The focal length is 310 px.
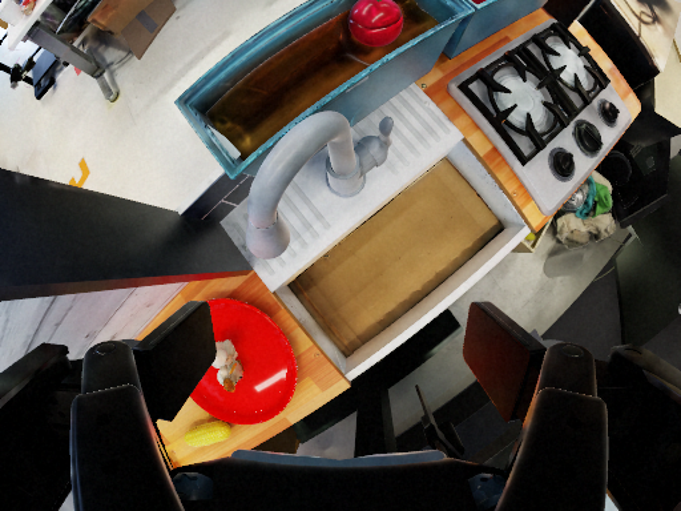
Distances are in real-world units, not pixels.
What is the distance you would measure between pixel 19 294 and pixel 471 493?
0.171m

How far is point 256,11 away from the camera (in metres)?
0.943

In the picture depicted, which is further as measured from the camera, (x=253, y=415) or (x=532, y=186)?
(x=253, y=415)

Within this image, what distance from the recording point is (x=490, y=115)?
1.100 ft

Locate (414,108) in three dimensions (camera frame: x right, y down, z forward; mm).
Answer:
(97, -193, 367)

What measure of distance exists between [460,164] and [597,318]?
3.227 ft

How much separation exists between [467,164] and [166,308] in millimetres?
485

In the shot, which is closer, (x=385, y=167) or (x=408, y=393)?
(x=385, y=167)

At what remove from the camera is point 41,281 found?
3.78 inches

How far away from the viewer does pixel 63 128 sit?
40.86 inches

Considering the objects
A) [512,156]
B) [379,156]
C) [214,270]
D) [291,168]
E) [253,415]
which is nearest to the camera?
[291,168]

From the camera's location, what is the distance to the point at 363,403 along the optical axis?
77.4 centimetres

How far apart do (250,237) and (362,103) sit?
0.169 meters

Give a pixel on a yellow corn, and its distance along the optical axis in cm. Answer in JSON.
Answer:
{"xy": [214, 430], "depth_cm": 36.6}

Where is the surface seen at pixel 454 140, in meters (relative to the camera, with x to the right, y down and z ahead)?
(0.148, -0.150, 0.365)

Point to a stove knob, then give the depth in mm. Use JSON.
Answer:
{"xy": [587, 139], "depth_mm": 323}

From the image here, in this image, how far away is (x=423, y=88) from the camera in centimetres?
36.5

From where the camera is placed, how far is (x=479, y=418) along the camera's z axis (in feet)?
2.541

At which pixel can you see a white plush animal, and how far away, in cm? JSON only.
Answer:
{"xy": [233, 370], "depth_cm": 34.8}

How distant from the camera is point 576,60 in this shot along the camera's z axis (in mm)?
324

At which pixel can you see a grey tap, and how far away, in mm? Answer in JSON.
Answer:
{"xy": [330, 129], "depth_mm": 171}
